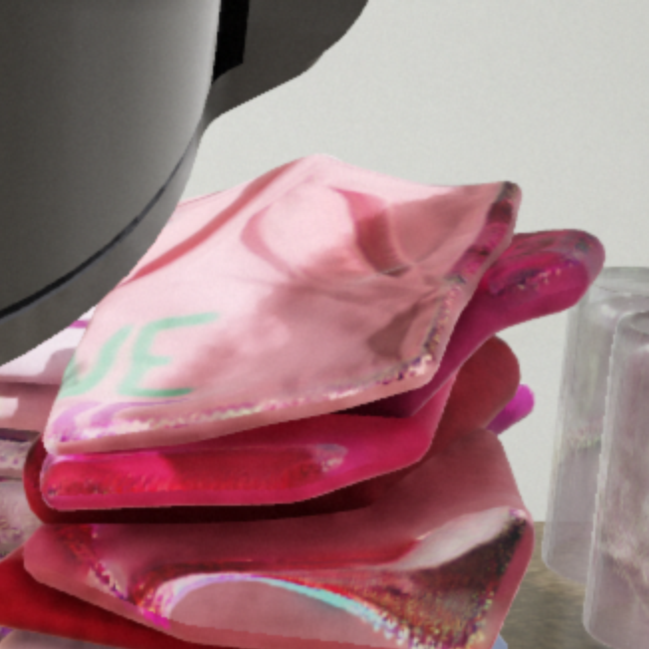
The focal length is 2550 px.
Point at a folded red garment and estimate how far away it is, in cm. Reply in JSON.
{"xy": [375, 446], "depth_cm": 68.1}
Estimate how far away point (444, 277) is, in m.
0.704
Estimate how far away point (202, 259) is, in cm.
76.6
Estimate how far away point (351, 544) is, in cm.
68.0
